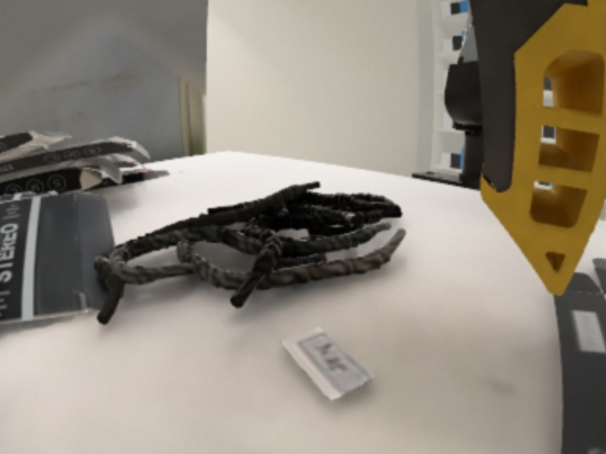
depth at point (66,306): 8.3 cm.
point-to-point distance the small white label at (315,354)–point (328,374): 0.7 cm.
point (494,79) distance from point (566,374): 6.2 cm.
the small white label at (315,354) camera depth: 7.0 cm.
